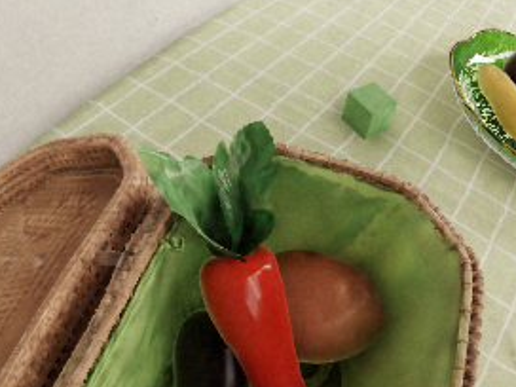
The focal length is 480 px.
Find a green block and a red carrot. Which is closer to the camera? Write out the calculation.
Green block: pixel (363, 107), depth ≈ 40.9 cm
Red carrot: pixel (207, 203), depth ≈ 22.7 cm
Compare the depths: 22.7 < 40.9
Closer: red carrot
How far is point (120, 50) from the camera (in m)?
0.47
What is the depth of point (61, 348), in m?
0.20
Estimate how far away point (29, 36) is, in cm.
36.9
